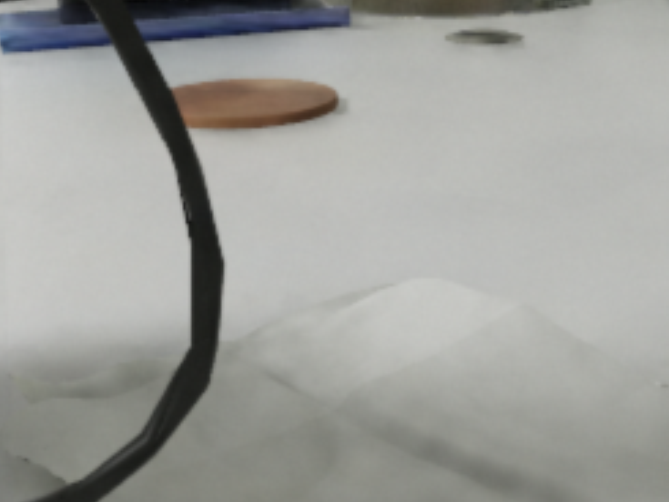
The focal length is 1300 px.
> Of the two, the blue mat located at column 309, row 4 and the round brown coaster located at column 307, row 105, which one is farther back?
(A) the blue mat (B) the round brown coaster
(A)
> The round brown coaster located at column 307, row 105 and the blue mat located at column 309, row 4: distance?
(A) 297mm (B) 419mm
(B)
> What's the 3D distance the spot at pixel column 427, row 246 to the spot at pixel column 582, row 454?
(A) 198mm (B) 43mm (C) 119mm (D) 72mm
(A)
> the spot at pixel column 211, row 159 or the spot at pixel column 375, row 356 nearer to camera
(A) the spot at pixel column 211, row 159 (B) the spot at pixel column 375, row 356
(B)
